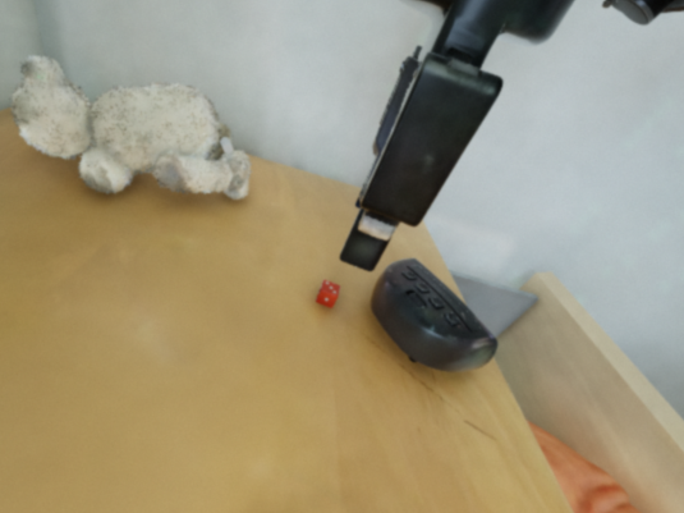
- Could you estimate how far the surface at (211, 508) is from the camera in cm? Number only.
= 12.4
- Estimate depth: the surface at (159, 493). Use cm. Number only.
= 12.0
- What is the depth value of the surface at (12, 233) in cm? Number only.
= 19.1
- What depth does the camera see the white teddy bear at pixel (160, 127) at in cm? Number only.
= 25.8
